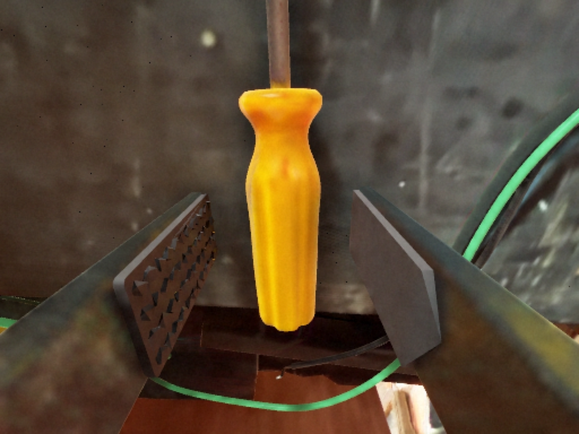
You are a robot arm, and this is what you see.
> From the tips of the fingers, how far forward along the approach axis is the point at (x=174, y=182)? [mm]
11mm
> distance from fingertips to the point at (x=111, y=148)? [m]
0.069m
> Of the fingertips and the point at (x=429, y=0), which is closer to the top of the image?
the point at (x=429, y=0)
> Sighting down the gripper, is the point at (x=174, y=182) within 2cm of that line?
nope
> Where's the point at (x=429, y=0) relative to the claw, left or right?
right
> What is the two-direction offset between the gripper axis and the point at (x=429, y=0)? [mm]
45mm to the right, then 69mm up
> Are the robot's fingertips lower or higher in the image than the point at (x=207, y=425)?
higher
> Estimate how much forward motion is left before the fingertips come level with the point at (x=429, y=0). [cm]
1.0cm
